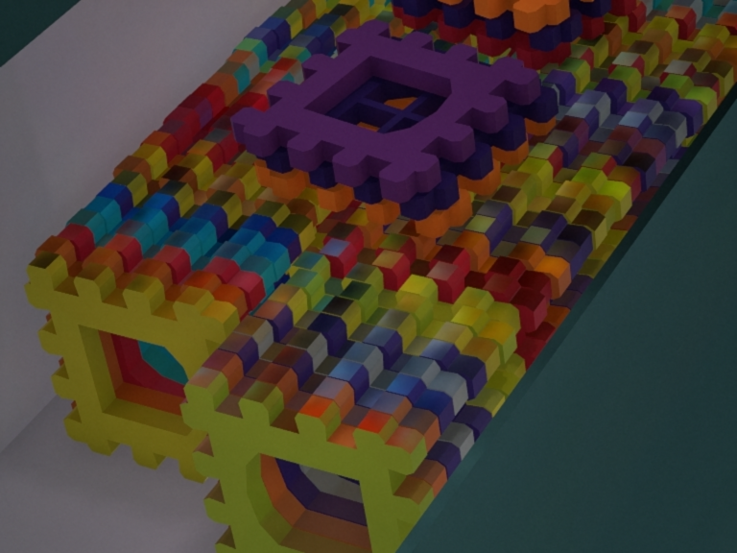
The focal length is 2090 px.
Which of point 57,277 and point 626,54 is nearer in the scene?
point 57,277

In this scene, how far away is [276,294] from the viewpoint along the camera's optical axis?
39.2 cm

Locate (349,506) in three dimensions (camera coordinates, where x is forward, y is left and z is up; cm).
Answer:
(39.5, 0.4, -4.3)

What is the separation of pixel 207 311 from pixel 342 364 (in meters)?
0.035

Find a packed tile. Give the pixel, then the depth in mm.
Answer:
[508,340], 376 mm

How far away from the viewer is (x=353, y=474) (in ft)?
1.199

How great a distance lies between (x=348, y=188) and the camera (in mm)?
411

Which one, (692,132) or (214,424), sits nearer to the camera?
(214,424)

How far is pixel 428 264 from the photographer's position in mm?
401

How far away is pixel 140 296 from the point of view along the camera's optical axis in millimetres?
399

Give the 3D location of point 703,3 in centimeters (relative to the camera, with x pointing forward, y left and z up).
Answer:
(46.0, -7.4, 6.0)

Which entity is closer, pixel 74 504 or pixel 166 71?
pixel 74 504

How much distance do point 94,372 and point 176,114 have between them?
0.202 feet

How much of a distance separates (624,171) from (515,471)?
13.3cm

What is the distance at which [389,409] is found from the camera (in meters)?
0.360

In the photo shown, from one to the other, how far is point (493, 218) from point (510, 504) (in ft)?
0.388

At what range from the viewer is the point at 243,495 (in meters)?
0.385

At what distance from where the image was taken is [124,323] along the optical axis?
0.406m
